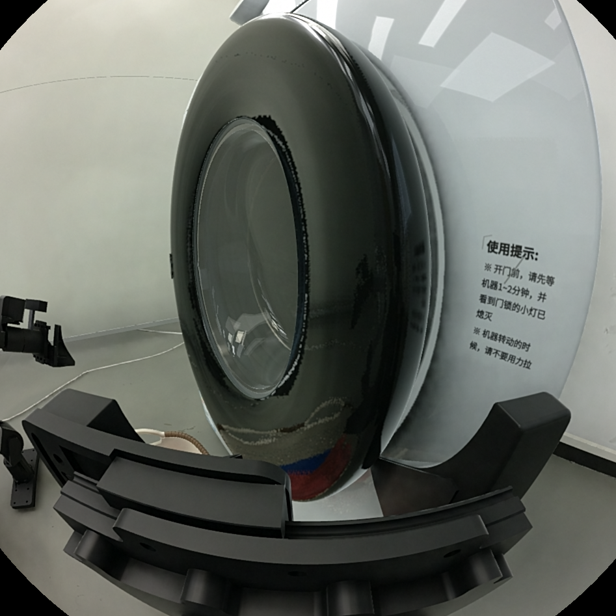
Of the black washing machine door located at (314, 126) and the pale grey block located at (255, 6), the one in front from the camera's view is the black washing machine door.
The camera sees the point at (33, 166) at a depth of 61.0 cm.
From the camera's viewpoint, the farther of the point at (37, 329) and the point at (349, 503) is the point at (37, 329).
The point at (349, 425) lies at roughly 10.8 cm from the camera.
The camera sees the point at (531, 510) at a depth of 33.2 cm.
